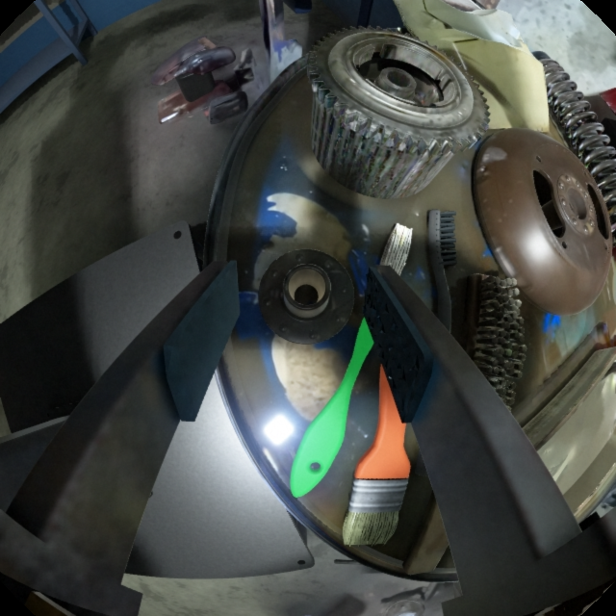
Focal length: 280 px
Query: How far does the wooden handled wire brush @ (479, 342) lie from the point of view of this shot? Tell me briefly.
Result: 144 mm from the camera.
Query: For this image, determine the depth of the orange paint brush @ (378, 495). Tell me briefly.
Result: Looks like 145 mm.
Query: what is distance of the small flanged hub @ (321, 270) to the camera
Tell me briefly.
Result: Roughly 126 mm from the viewpoint.
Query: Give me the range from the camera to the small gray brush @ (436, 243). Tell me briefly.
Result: Somewhere near 160 mm.
